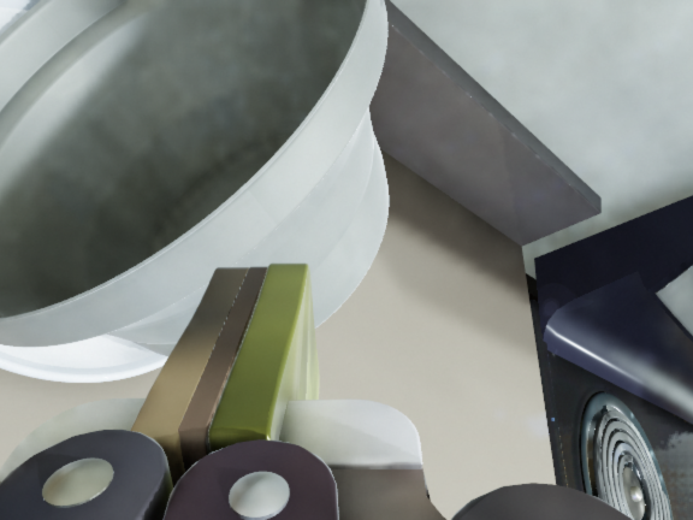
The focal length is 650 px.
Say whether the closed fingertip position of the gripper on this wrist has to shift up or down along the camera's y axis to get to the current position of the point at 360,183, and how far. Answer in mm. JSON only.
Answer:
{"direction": "up", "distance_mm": 40}

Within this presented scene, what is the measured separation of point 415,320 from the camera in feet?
1.80

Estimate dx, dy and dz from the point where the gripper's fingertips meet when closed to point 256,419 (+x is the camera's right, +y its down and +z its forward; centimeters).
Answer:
(0.2, 0.4, -3.7)

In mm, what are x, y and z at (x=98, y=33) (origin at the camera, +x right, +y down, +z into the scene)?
(-127, -116, 342)

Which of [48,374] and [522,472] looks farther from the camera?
[522,472]

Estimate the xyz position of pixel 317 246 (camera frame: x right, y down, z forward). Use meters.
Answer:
(-0.011, -0.005, 0.251)

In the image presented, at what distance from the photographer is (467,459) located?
1.758ft

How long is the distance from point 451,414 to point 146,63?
35.8 centimetres

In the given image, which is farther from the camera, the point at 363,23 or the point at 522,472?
the point at 522,472

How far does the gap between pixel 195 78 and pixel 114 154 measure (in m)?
0.06

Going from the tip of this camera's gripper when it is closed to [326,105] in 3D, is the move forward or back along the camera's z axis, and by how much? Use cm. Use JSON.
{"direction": "forward", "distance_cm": 10.3}

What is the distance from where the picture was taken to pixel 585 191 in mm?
676

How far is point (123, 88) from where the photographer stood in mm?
349

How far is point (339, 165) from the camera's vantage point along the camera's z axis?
9.26 inches

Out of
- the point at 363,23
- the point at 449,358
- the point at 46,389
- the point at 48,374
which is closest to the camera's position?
the point at 363,23

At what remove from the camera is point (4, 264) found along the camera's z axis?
0.945ft

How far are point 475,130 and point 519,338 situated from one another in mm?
230

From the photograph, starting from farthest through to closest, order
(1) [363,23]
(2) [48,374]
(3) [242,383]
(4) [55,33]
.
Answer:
1. (4) [55,33]
2. (2) [48,374]
3. (1) [363,23]
4. (3) [242,383]

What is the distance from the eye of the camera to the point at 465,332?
0.60 m

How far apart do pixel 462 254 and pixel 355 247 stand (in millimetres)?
389

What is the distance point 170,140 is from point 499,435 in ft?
1.28

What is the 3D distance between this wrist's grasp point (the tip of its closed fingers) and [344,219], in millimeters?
168

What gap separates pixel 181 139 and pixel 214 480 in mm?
345

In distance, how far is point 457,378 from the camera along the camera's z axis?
56.6 centimetres

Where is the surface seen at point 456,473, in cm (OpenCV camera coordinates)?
(8.8, 17.1, 51.9)

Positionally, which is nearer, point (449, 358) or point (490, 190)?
point (449, 358)

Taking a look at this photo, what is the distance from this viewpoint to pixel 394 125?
57.5cm
